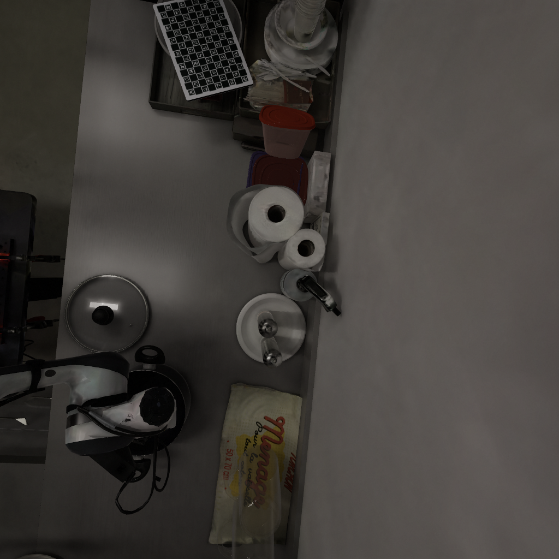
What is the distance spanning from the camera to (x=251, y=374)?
0.920 meters

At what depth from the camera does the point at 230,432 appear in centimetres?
90.9

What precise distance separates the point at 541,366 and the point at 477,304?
0.074m

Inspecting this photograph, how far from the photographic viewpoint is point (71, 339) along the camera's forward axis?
86.4cm

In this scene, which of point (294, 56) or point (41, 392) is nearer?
point (294, 56)

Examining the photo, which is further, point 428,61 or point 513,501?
point 428,61

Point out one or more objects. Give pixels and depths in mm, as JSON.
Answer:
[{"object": "glass lid", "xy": [104, 305], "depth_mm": 844}, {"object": "paper towel roll", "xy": [291, 257], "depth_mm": 654}, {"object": "checkerboard calibration board", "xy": [210, 55], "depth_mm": 804}]

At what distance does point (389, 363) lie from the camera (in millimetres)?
419

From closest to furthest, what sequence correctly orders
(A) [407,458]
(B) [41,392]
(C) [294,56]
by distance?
(A) [407,458] → (C) [294,56] → (B) [41,392]

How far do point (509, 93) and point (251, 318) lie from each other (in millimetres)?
787

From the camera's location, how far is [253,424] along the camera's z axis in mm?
917

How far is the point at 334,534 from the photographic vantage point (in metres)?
0.566

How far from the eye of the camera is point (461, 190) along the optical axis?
1.002ft

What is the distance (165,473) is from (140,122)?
112.1 centimetres

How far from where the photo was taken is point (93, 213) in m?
0.871

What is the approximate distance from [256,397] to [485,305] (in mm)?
798

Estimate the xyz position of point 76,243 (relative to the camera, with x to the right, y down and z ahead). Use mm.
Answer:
(-632, -113, 866)

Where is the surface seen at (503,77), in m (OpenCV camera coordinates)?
(0.212, -0.192, 0.265)
